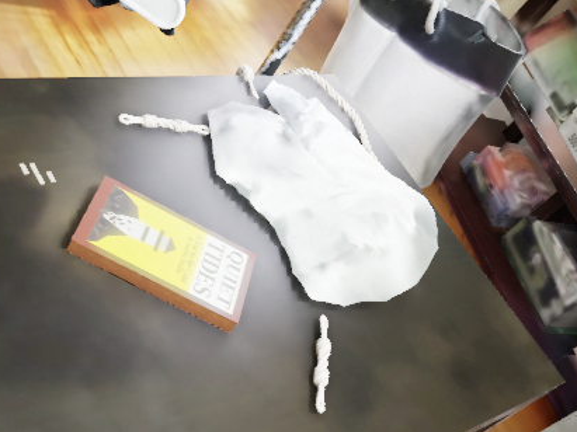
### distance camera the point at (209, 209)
Approx. 91.2 cm.

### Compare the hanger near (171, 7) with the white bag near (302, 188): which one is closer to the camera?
The hanger.

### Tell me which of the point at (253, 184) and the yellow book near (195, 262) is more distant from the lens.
The point at (253, 184).

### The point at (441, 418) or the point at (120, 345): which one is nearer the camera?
The point at (120, 345).

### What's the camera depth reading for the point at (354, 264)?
Approx. 89.3 cm.

